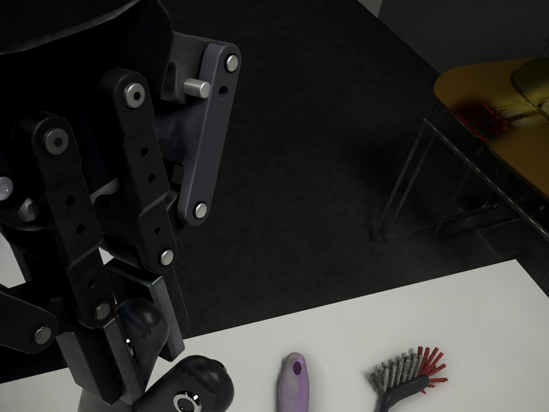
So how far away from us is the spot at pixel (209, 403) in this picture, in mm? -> ~210 mm
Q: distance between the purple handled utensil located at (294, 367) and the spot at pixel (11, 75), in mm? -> ~557 mm
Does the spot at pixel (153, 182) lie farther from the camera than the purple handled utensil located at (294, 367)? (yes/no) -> No
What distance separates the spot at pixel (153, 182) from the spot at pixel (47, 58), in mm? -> ~46 mm
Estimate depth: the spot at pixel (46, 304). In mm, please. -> ~187 mm
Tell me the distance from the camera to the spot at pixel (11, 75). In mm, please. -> ~156 mm
